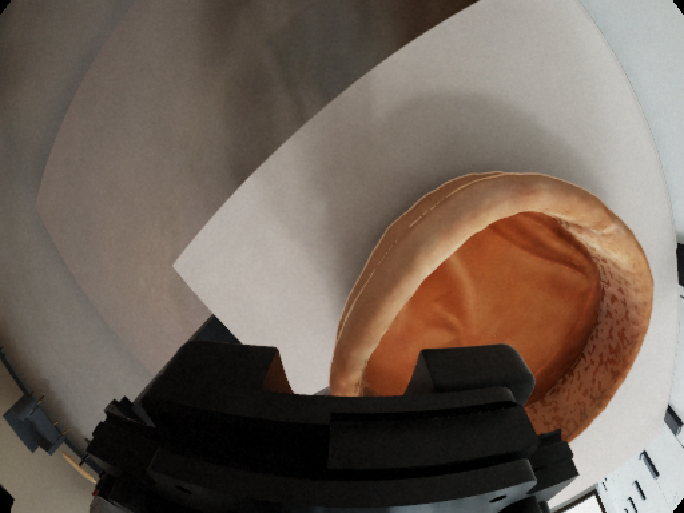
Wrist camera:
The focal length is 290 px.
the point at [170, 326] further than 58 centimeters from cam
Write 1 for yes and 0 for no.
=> 1
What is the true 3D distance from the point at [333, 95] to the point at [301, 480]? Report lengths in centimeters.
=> Around 96.4 centimeters.
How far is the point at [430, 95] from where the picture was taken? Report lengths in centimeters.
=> Around 15.2 centimeters.
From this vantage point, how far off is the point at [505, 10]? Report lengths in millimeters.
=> Around 122 millimeters.
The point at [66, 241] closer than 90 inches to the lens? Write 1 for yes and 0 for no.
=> 1
